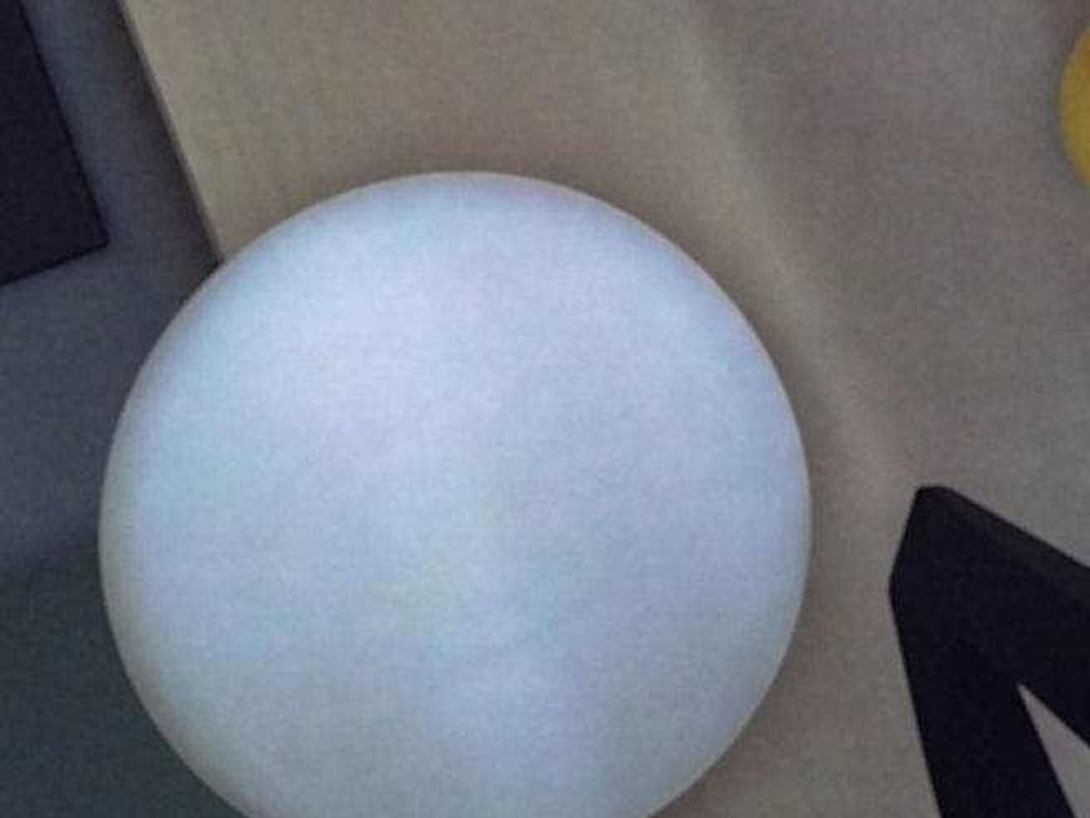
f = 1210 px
The width of the white rounded disc is 6.3 cm.
